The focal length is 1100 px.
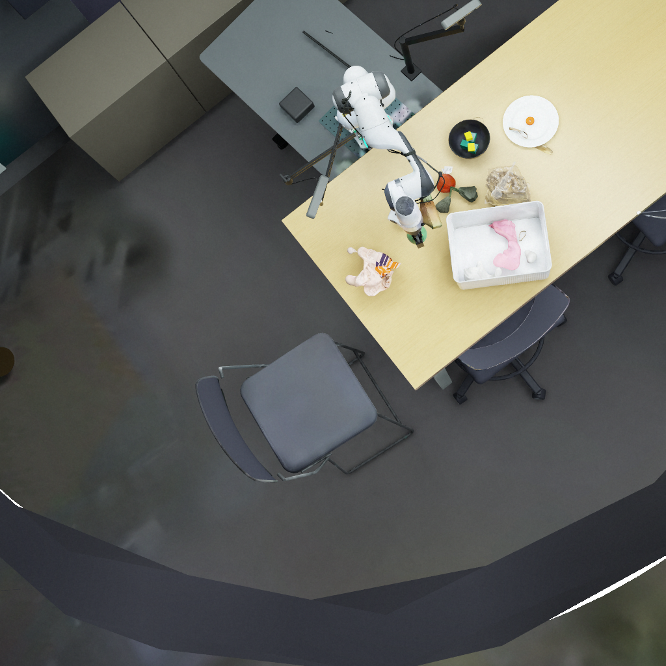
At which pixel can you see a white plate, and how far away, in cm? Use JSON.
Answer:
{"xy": [546, 118], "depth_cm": 451.4}

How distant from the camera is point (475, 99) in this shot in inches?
180.77

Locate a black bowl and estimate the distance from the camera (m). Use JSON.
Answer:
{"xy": [457, 133], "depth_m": 4.552}

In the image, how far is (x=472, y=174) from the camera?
14.851 feet

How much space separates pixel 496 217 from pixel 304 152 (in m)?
0.939

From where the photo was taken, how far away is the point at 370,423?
182.10 inches

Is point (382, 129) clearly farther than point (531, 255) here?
No

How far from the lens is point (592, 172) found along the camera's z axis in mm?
4433

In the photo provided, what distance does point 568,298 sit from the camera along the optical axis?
423.0 cm

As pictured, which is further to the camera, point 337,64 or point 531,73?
point 337,64

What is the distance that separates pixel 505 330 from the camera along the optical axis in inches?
183.34

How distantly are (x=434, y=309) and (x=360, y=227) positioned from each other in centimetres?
47.4

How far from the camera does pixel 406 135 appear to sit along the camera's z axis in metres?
4.616

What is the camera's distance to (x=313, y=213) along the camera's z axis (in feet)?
13.957

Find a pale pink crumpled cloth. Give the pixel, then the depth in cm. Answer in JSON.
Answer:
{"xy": [369, 278], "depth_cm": 440.2}

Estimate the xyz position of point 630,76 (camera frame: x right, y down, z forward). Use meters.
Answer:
(1.218, -1.050, 4.485)

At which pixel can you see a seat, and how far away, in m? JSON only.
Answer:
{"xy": [332, 411], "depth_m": 4.661}

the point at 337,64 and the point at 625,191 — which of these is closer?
the point at 625,191

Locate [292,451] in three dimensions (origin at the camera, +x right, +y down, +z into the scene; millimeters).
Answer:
(-173, 502, 4656)

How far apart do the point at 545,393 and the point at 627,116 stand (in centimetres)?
141.9

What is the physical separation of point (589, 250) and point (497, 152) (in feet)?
1.837
